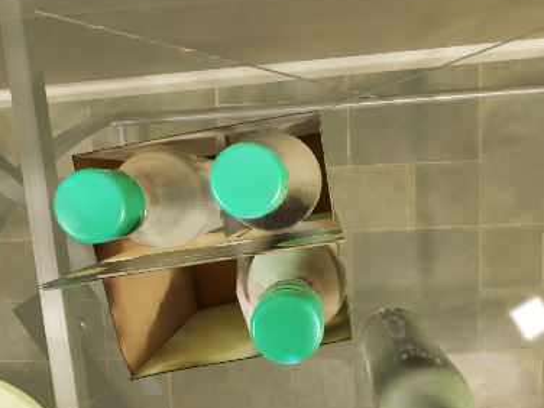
- range offset pixel (177, 290) behind pixel (143, 350) (cm): 6.0
- camera-to-pixel (369, 350) distance (cm): 26.8
- pixel (128, 306) depth value (cm): 22.8
- Euclidean pixel (164, 355)–pixel (128, 306) (cm): 3.4
- pixel (164, 355) distance to camera (cm): 23.9
- camera range to pixel (187, 164) (cm): 21.2
